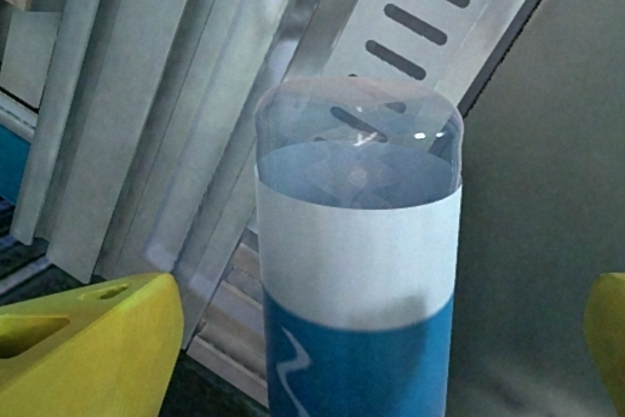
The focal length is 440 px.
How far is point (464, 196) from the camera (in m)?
0.126
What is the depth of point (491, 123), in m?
0.119
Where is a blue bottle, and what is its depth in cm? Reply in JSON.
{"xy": [370, 367], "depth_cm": 9.2}
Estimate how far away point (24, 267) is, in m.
0.177
